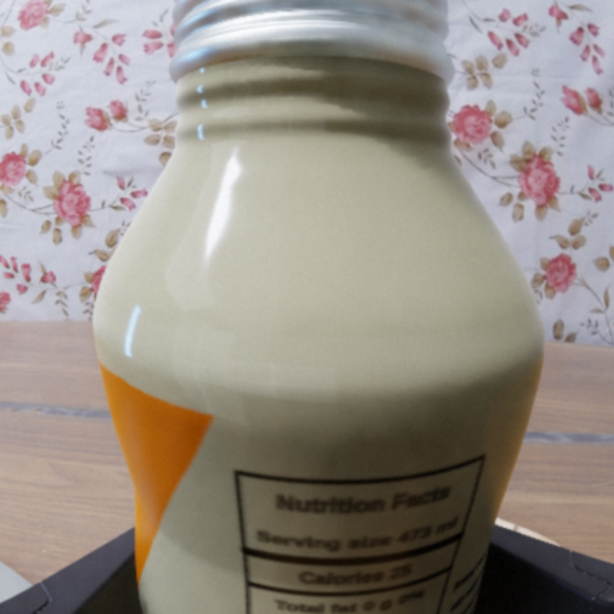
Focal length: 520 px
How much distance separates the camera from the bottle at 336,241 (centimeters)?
about 4.8 centimeters
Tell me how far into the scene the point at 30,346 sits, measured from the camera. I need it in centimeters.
about 57.7 centimeters
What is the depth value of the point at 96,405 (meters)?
about 0.424 meters
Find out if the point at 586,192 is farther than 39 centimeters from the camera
yes
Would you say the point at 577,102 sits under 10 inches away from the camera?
no
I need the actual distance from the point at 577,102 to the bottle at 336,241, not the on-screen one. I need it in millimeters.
about 680 millimeters
